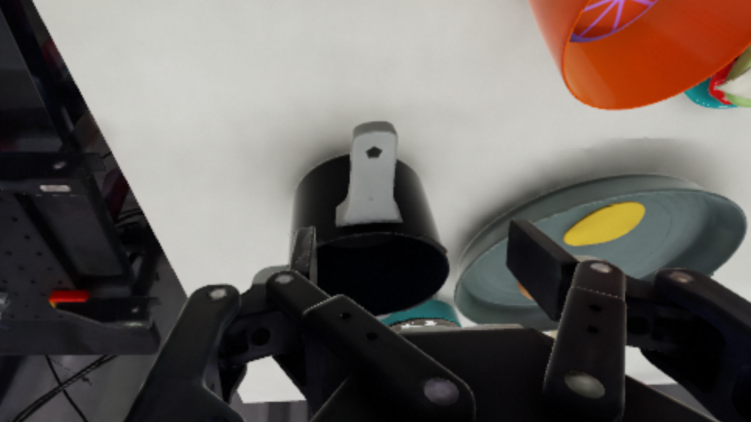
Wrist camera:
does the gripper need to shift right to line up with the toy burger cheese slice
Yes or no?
Yes.
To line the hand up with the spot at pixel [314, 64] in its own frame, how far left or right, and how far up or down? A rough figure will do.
4 centimetres to the left, then 7 centimetres up.
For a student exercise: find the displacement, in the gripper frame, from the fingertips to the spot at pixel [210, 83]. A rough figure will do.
11 centimetres to the left, then 6 centimetres up, then 10 centimetres forward.
